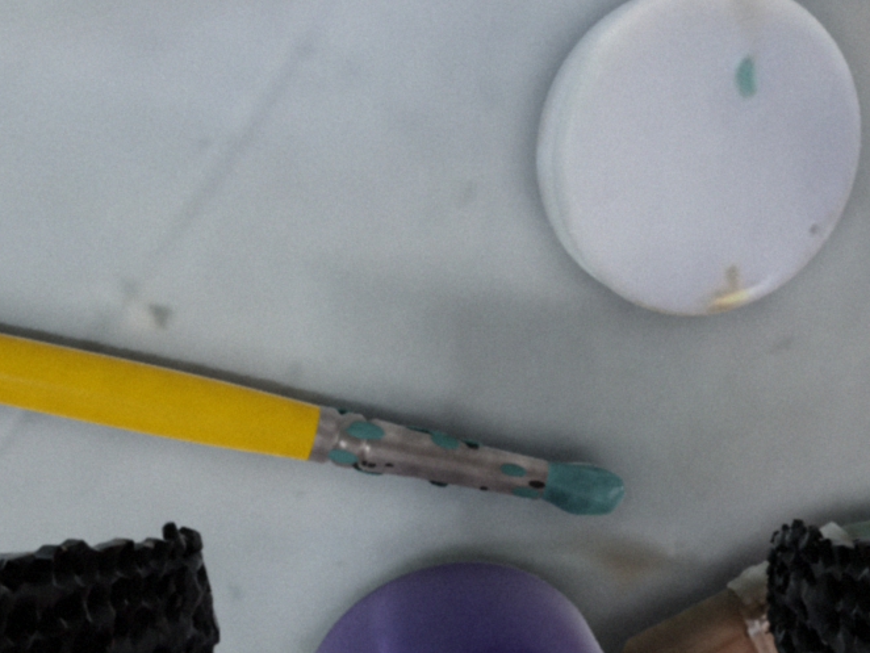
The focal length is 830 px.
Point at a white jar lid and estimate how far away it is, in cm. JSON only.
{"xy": [703, 164], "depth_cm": 17.1}
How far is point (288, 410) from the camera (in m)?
0.174
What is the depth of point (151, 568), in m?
0.097
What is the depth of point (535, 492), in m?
0.191
